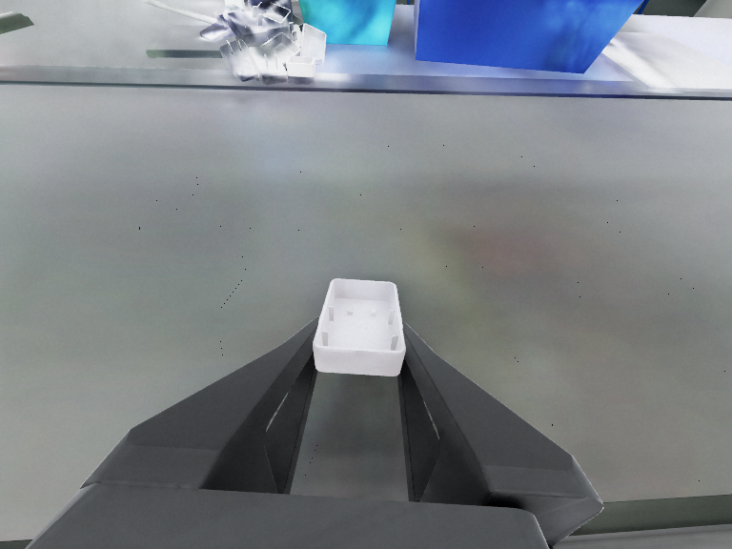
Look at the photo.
What is the depth value of the white plug housing at (362,320) (inches)? Format: JSON
Answer: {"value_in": 5}
How far apart, point to point, are the white plug housing at (362,320) and the surface at (431,500) (inches)? Format: JSON
Answer: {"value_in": 3}
Is the surface at (219,252) further back in the scene than the surface at (514,533)? Format: JSON
Answer: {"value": true}
For the surface at (681,300) and the surface at (589,525), whose distance to the camera is larger? Format: JSON
Answer: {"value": "surface at (681,300)"}
Estimate depth: the surface at (520,412). Use inches. Format: JSON
Answer: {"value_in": 5}
For this image, determine the depth of the surface at (132,403). Use inches. Format: JSON
Answer: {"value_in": 5}
the camera and the surface at (431,500) more than 3.9 inches apart? Format: JSON
Answer: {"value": false}
